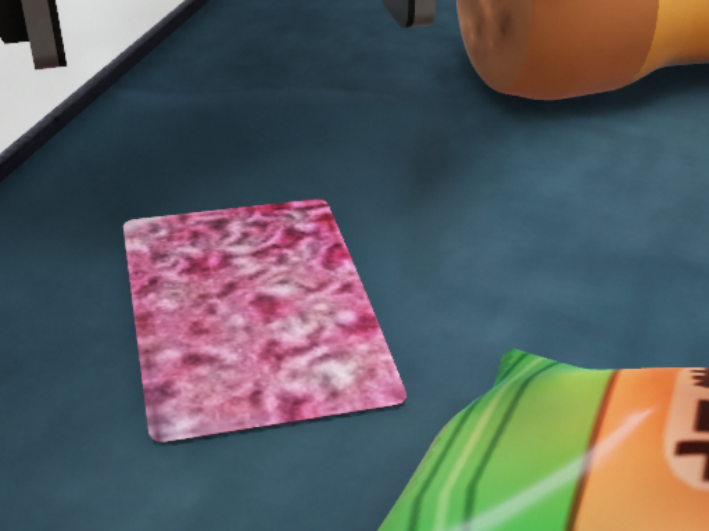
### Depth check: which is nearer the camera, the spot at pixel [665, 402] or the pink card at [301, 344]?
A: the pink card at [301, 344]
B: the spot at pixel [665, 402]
B

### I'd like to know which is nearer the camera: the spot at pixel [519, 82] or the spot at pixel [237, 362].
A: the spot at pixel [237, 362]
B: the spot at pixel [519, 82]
A

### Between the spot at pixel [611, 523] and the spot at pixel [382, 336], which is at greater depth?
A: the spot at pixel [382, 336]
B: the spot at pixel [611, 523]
A

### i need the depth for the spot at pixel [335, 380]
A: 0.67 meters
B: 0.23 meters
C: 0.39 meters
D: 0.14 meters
B

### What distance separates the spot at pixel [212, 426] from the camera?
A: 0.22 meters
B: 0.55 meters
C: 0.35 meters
A

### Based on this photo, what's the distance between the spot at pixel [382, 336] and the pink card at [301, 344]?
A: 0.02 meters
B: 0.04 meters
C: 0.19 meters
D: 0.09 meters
A

